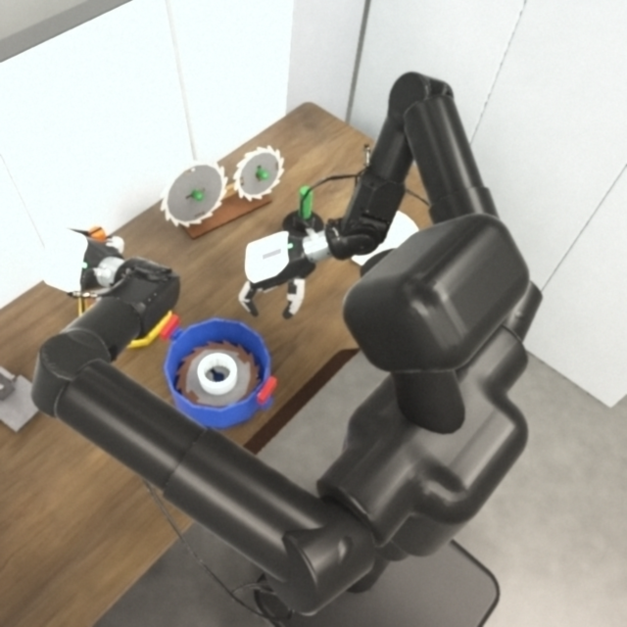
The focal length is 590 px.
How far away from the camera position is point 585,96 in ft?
4.743

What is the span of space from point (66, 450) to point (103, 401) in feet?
1.646

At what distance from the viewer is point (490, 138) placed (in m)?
1.693

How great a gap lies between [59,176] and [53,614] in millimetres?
754

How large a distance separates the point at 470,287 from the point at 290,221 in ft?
2.853

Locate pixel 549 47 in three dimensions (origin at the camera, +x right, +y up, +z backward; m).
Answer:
(0.569, 0.643, -1.434)

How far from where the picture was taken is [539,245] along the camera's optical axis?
179.9cm

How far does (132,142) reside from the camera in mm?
1215

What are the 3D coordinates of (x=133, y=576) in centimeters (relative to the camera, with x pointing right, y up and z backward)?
(-28.5, -41.7, -94.2)

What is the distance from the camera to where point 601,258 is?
1682 millimetres

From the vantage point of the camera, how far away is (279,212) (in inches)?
54.32

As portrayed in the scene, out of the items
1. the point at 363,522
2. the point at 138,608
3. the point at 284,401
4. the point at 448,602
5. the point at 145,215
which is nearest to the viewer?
the point at 363,522

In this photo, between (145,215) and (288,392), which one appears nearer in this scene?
(288,392)

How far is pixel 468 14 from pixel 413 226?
24.04 inches

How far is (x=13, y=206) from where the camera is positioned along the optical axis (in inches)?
42.54

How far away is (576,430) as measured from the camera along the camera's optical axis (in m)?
1.955

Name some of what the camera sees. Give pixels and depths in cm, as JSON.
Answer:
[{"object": "large saw blade", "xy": [180, 214], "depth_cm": 123.8}, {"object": "small blade", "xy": [260, 159], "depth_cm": 128.5}, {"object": "white ring", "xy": [220, 360], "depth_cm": 110.6}]

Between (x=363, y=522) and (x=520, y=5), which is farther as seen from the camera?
(x=520, y=5)
